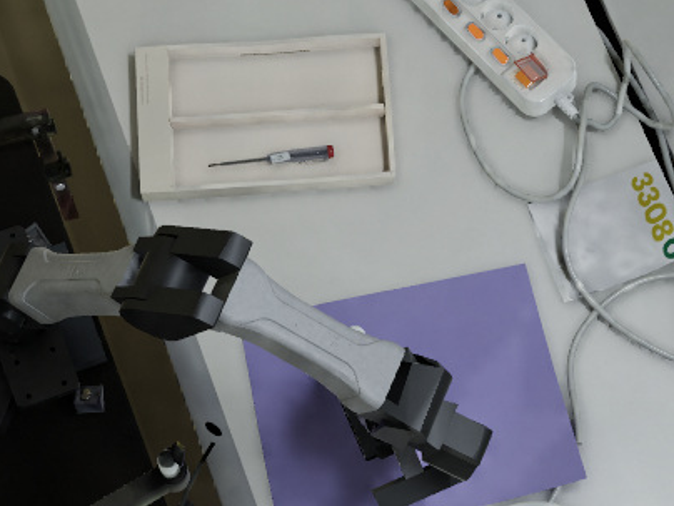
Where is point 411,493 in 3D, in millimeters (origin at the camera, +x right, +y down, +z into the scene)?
(74, 239, 2302)

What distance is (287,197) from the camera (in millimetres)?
2579

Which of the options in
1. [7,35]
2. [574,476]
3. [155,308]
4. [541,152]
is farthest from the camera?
[7,35]

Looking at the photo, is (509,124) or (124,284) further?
(509,124)

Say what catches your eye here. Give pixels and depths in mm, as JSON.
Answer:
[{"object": "white power strip", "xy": [479, 15], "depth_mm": 2606}, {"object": "clear screwdriver", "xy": [306, 156], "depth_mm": 2578}, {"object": "power strip cord", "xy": [583, 167], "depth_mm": 2553}, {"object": "white box", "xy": [294, 84], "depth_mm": 2628}]

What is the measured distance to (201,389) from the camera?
250.1cm

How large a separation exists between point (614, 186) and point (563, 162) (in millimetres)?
64

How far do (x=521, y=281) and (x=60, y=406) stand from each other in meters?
0.517

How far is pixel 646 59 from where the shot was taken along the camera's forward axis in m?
2.629

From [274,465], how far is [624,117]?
0.561m

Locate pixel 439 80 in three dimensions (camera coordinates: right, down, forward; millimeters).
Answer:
(116, -195, 2627)

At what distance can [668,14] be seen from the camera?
2649 mm

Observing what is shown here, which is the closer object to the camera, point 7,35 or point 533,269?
point 533,269

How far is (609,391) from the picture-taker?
8.148 feet

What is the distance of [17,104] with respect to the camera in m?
2.616

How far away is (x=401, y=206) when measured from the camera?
2.571m

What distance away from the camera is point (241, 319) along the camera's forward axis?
2.087m

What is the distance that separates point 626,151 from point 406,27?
29.1cm
